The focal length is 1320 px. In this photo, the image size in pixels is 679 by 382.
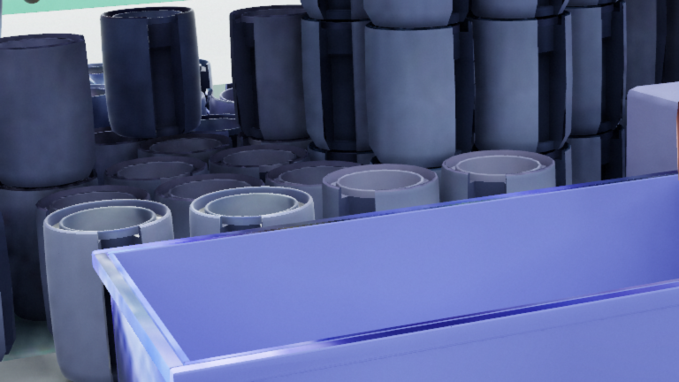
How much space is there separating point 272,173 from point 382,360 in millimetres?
455

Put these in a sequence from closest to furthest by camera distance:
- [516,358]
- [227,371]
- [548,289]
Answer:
1. [227,371]
2. [516,358]
3. [548,289]

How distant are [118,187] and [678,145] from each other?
0.445 meters

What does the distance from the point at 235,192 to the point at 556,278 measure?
24.3cm

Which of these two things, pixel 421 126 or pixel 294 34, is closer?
pixel 421 126

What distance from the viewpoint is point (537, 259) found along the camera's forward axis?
0.908 metres

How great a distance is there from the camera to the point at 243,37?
1200 millimetres

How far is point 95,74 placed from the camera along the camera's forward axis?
4.913 feet

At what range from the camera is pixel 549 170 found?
1.001 m

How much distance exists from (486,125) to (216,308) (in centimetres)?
35.6

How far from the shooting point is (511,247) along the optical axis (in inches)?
35.40

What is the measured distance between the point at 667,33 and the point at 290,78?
0.427 metres

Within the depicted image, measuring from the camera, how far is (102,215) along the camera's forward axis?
94.9cm

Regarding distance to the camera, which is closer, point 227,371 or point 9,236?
point 227,371

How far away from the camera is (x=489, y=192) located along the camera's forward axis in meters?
0.999

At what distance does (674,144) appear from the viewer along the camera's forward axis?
1017 mm

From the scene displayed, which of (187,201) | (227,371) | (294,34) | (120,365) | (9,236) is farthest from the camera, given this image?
(294,34)

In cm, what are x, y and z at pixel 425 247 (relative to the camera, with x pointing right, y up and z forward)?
(5.7, -3.7, 87.6)

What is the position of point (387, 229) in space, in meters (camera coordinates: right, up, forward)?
(0.032, -0.025, 0.864)

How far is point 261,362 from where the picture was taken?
24.54 inches

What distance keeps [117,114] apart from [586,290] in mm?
508

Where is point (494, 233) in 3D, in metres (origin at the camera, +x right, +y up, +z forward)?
(0.105, -0.028, 0.892)

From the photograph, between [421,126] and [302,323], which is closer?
[302,323]
